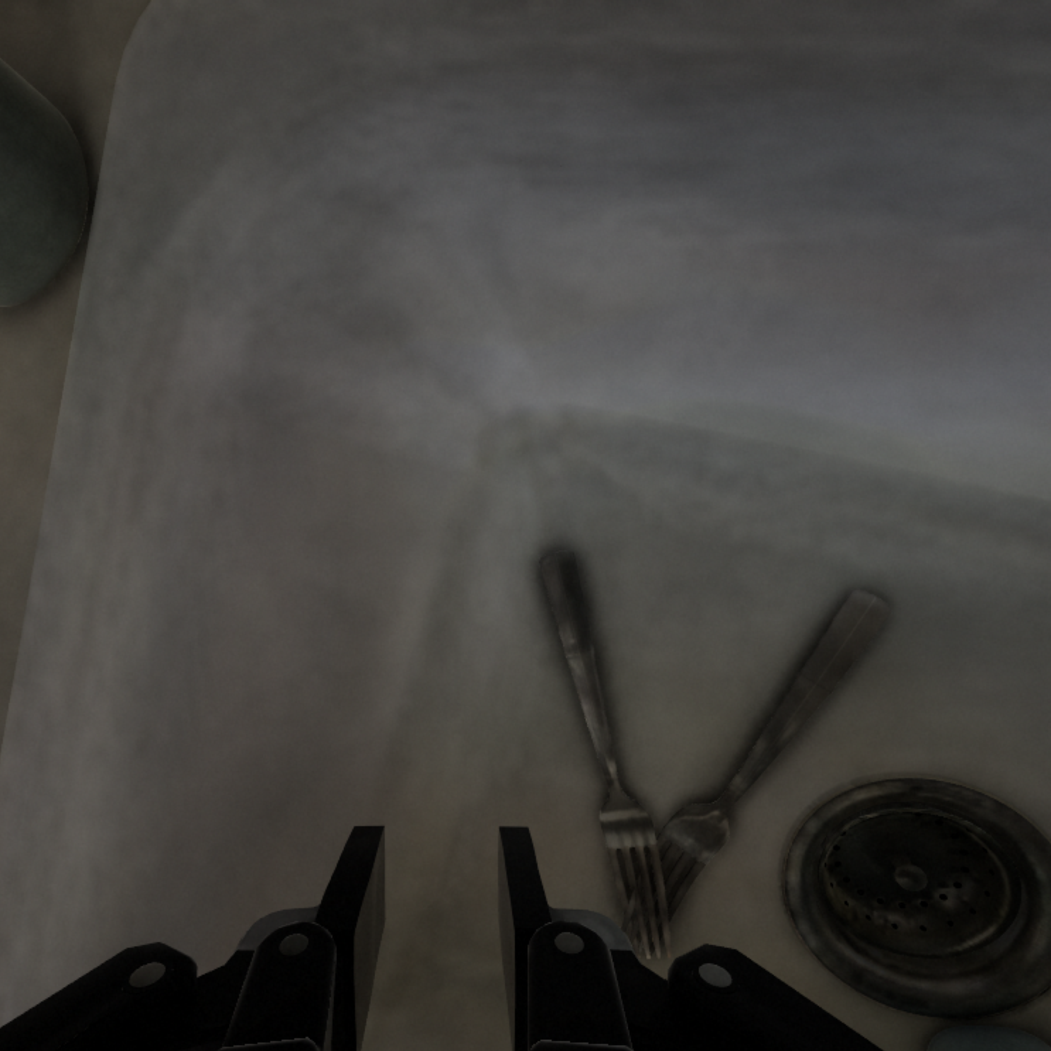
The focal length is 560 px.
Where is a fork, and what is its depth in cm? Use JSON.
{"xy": [624, 818], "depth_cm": 29.5}
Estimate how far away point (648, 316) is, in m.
0.148
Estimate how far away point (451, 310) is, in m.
0.165
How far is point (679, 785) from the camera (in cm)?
29.0
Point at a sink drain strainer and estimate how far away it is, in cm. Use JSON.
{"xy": [890, 855], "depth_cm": 28.2}
